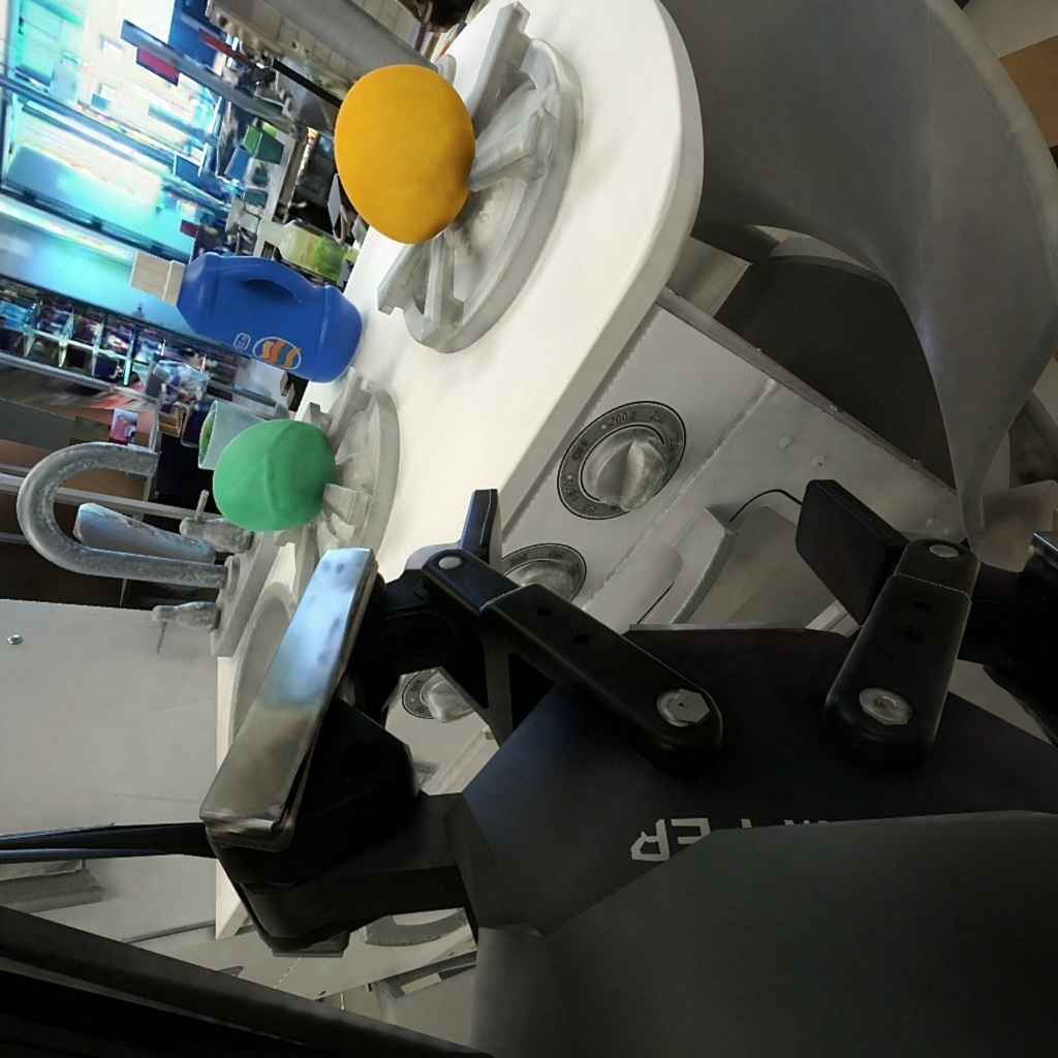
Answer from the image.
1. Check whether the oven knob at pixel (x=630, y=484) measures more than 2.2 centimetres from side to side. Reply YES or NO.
YES.
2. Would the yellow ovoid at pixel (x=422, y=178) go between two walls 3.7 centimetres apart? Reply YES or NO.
NO.
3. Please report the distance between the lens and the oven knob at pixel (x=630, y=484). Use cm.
22.3 centimetres.
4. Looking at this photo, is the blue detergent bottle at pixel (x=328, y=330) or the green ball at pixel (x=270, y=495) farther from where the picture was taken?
The blue detergent bottle.
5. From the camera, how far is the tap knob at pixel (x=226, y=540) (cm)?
44.6 centimetres.
